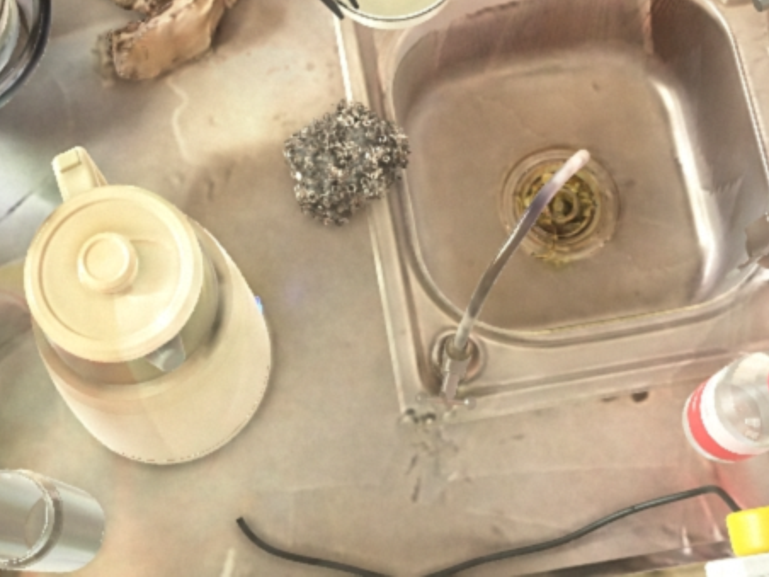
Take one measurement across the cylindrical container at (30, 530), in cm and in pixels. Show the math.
Physical span ≈ 6.2 cm
Edge pixels: (28, 569), (34, 471)
Apparent span = √((34 - 28)² + (569 - 471)²) = 98 px
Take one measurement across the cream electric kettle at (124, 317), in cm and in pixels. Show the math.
Physical span ≈ 14.3 cm
Edge pixels: (56, 386), (209, 233)
Apparent span = √((209 - 56)² + (386 - 233)²) = 216 px
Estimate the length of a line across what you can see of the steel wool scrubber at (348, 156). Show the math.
Physical span ≈ 9.5 cm
Edge pixels: (296, 195), (394, 123)
Apparent span = √((394 - 296)² + (195 - 123)²) = 122 px
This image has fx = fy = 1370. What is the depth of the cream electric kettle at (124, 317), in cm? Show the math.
Depth = focal length × physical span / apparent span = 1370 × 14.3 / 216 = 90.7 cm
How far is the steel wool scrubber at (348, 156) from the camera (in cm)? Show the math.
Depth = focal length × physical span / apparent span = 1370 × 9.5 / 122 = 106.7 cm
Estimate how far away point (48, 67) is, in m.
1.144
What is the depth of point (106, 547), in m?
1.025
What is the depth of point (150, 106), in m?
1.129
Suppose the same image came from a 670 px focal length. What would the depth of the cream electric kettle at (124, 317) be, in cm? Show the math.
Depth = focal length × physical span / apparent span = 670 × 14.3 / 216 = 44.4 cm
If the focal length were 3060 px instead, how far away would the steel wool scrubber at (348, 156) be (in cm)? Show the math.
Depth = focal length × physical span / apparent span = 3060 × 9.5 / 122 = 238.3 cm
